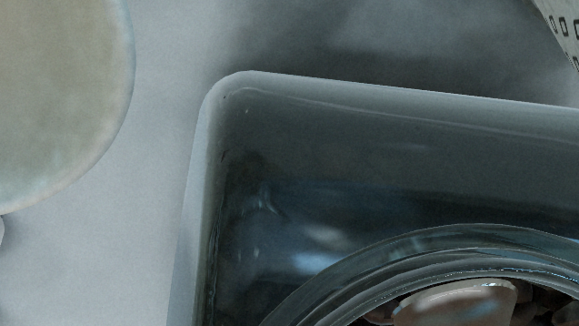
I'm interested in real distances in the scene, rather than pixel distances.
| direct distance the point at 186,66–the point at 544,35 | 12.0 cm |
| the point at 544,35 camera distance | 25.9 cm |
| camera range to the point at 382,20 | 25.6 cm |
